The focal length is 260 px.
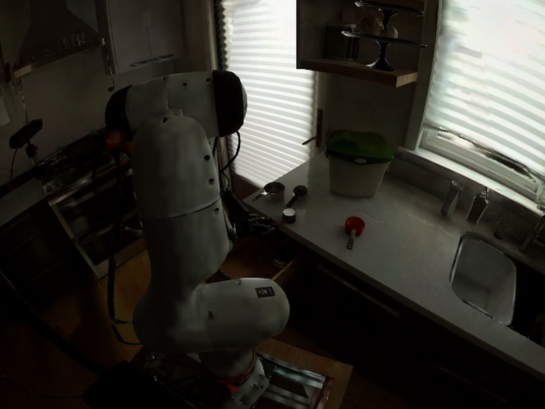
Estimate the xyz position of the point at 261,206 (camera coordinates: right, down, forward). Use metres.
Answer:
(-0.046, 0.008, 1.018)

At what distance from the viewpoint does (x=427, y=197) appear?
1045 millimetres

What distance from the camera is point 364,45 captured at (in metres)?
0.956

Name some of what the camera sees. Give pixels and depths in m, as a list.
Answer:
- cake stand (399, 9): 0.592 m
- cabinet (410, 377): 0.844 m
- oven door (80, 205): 1.377 m

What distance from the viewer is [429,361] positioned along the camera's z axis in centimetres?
72.0

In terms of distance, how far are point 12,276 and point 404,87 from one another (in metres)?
2.707

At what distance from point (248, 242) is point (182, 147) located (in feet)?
2.801

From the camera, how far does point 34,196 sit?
1161 mm

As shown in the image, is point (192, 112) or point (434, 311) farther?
point (434, 311)

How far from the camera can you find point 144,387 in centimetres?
42.7

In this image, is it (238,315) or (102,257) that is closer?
(238,315)

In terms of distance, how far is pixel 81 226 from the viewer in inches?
56.07

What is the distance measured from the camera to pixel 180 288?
28.7cm

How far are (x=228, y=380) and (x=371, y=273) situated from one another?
1.722 feet

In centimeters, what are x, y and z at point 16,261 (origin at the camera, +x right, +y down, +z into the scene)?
(-183.3, 40.6, 114.2)

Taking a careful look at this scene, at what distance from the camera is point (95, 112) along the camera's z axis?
5.755 feet

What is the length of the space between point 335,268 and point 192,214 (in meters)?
0.701

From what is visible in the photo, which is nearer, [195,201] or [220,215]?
[195,201]
